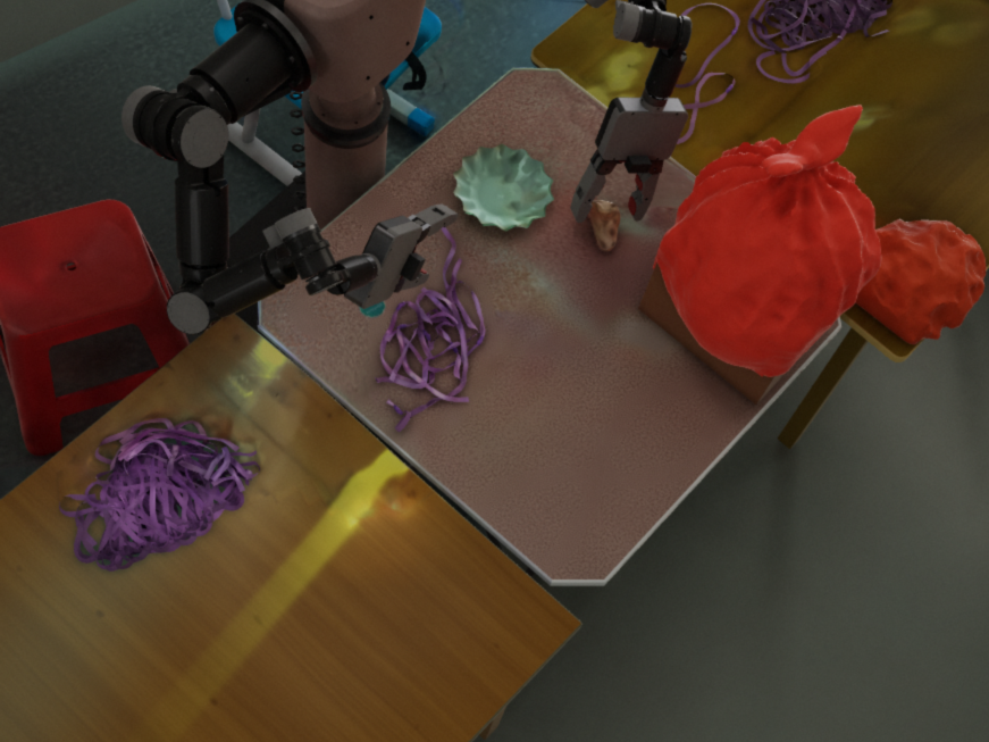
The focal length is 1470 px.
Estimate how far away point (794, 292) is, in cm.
247.6
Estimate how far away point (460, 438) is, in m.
2.641
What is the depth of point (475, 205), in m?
2.810
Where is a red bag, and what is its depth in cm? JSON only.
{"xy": [908, 302], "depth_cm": 284.6}
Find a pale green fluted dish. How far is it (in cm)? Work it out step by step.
Location: (499, 191)
Edge pixels: (454, 189), (549, 184)
Size in pixels = √((549 − 454)² + (189 − 184)²) = 95 px
Actual size ≈ 18.6 cm
Depth = focal length × actual size / size in pixels = 1470 × 18.6 / 95 = 287.8 cm
